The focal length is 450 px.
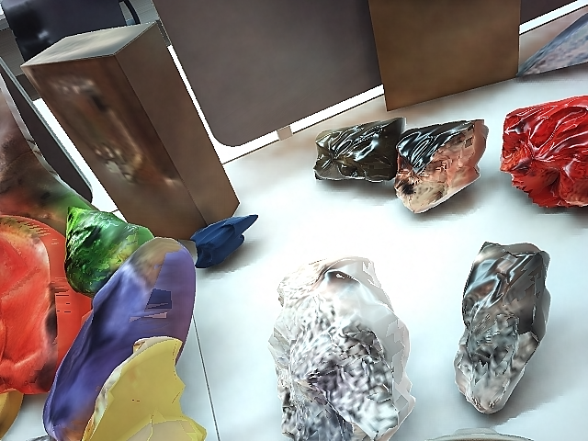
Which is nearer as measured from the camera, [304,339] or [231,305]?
[304,339]

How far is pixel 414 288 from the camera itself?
42.1 centimetres

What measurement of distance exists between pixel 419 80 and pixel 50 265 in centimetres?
52.5

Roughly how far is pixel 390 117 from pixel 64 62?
426 mm

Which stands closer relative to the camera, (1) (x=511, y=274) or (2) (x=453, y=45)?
(1) (x=511, y=274)

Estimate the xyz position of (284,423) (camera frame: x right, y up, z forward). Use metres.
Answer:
(-0.007, -0.147, 0.328)

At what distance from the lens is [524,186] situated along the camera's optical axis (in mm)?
443

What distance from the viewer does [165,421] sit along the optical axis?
32.1cm

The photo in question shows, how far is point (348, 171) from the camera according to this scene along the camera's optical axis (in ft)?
1.755

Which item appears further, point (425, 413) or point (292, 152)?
point (292, 152)

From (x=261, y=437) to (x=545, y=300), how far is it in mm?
235

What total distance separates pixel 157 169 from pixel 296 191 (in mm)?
180

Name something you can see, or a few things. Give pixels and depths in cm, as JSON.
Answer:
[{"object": "dark packet", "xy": [341, 152], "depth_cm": 53.7}, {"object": "crinkled grey packet", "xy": [518, 293], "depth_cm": 31.0}, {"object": "crumpled translucent bag", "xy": [352, 377], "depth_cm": 30.1}, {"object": "upright brown container", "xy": [130, 102], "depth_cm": 43.9}]

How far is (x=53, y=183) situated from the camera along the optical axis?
48.8cm

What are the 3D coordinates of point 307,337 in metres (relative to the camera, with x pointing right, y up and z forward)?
(0.009, -0.083, 0.319)

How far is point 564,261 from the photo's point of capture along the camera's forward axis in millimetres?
398

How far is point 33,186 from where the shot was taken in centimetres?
48.4

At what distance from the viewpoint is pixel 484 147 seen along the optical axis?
483 millimetres
